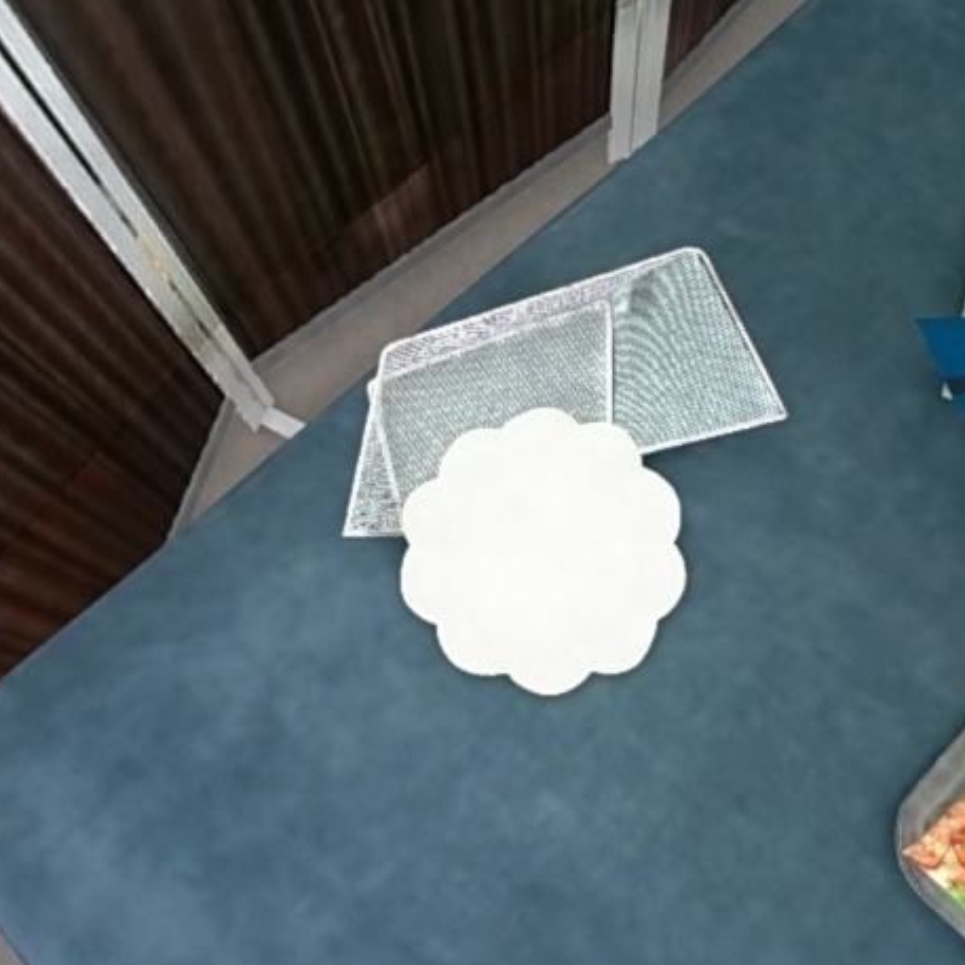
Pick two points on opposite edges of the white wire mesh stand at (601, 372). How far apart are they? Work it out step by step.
Actual size ≈ 23.4 cm
Edges: (361, 447), (745, 329)
Size in pixels = √((745 - 361)² + (447 - 329)²) = 402 px
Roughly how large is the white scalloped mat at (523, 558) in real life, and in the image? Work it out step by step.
Actual size ≈ 17.4 cm
Edges: (405, 599), (679, 505)
Size in pixels = √((679 - 405)² + (599 - 505)²) = 290 px
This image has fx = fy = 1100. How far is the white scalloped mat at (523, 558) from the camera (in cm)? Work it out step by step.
Depth = focal length × actual size / size in pixels = 1100 × 17.4 / 290 = 66.0 cm
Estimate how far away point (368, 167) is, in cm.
125.0
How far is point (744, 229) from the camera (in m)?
0.724
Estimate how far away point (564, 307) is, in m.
0.709
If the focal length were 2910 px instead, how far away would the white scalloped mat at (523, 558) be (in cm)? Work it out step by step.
Depth = focal length × actual size / size in pixels = 2910 × 17.4 / 290 = 174.6 cm
